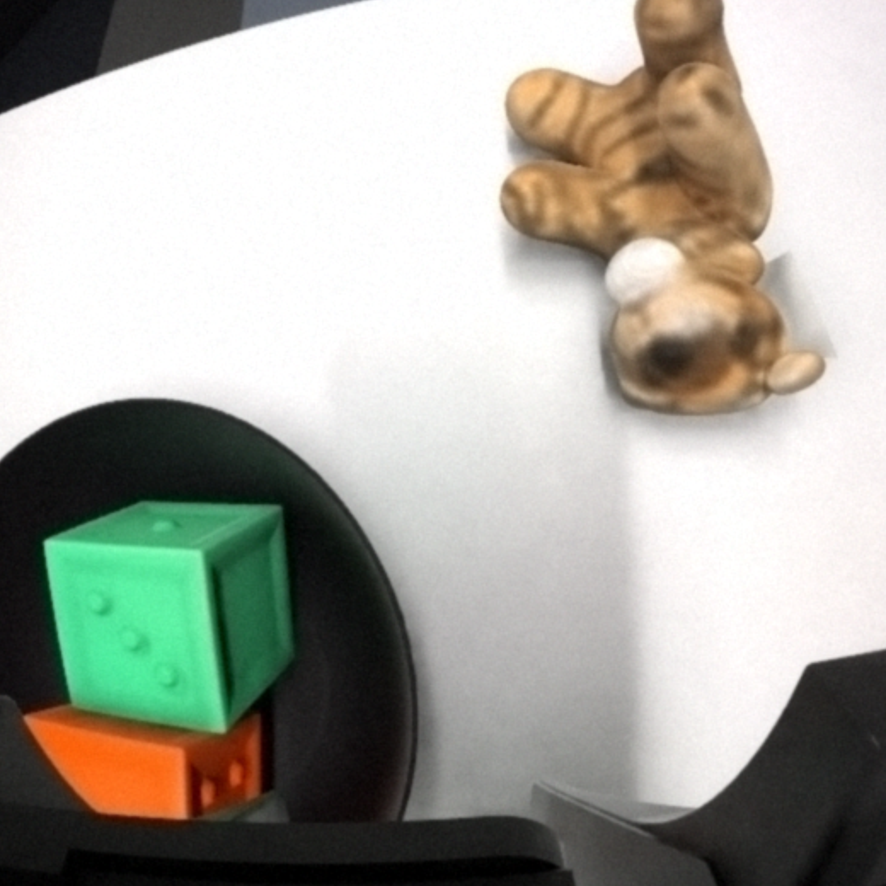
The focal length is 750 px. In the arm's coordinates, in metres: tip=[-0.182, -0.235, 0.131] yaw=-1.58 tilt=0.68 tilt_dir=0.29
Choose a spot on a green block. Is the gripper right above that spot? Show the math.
Green block: at (189, 627)
Going straight down, the gripper lands at: (464, 741)
Offset right in the image ≈ -0.061 m
Offset up in the image ≈ 0.039 m
Image right, in the arm's axes = (cos(yaw), sin(yaw)) = (cos(-1.58), sin(-1.58)) = (-0.009, -1.000)
Image up, in the arm's axes = (-sin(yaw), cos(yaw)) = (1.000, -0.009)
Move = offset right × image right + offset up × image up = -0.061 × (-0.009, -1.000) + 0.039 × (1.000, -0.009) = (0.040, 0.061) m
New position = tip + move = (-0.182, -0.235) + (0.040, 0.061) = (-0.142, -0.174) m
Distance to move = √(0.040² + 0.061²) = 0.073 m
Lined up (within 0.02 m)? 0.073 ≥ 0.02, so no
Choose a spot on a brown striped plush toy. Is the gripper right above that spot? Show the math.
Brown striped plush toy: at (706, 309)
Going straight down, the gripper lands at: (464, 741)
Offset right in the image ≈ 0.083 m
Offset up in the image ≈ 0.120 m
Image right, in the arm's axes = (cos(yaw), sin(yaw)) = (cos(-1.58), sin(-1.58)) = (-0.009, -1.000)
Image up, in the arm's axes = (-sin(yaw), cos(yaw)) = (1.000, -0.009)
Move = offset right × image right + offset up × image up = 0.083 × (-0.009, -1.000) + 0.120 × (1.000, -0.009) = (0.119, -0.084) m
New position = tip + move = (-0.182, -0.235) + (0.119, -0.084) = (-0.063, -0.319) m
Distance to move = √(0.119² + (-0.084)²) = 0.146 m
Lined up (within 0.02 m)? 0.146 ≥ 0.02, so no
